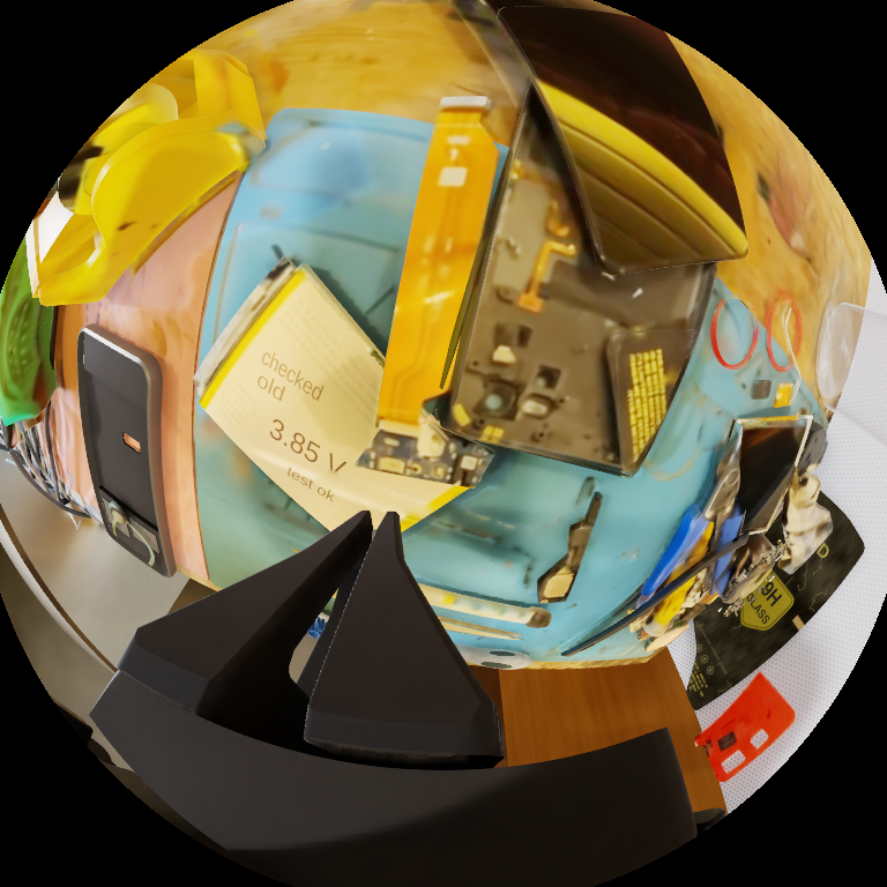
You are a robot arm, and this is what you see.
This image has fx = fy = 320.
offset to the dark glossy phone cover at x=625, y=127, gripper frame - Right 0.074 m, then up 0.129 m, then forward 0.010 m.
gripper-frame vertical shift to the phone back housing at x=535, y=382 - Up 0.043 m.
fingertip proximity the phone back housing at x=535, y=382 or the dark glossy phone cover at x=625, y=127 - The phone back housing.
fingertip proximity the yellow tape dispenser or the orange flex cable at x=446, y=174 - The orange flex cable.
